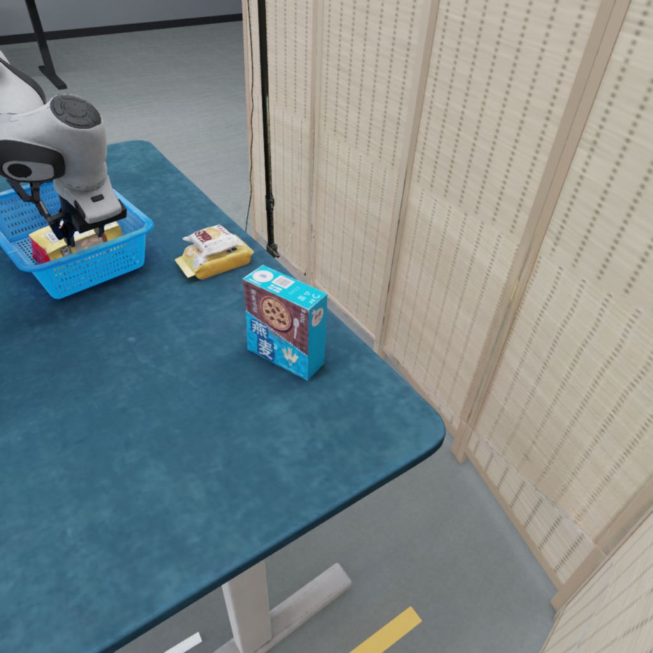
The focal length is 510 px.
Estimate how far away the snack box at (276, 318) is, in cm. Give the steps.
Physical size ≈ 15.0 cm
Endpoints: (245, 305), (325, 340)
Size in pixels = √((325 − 245)² + (340 − 305)²) = 87 px
Distance = focal length × physical size ÷ size in pixels = 510 × 15.0 ÷ 87 = 87.9 cm
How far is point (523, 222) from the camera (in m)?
1.178
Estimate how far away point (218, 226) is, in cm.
114.0
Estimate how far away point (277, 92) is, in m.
1.990
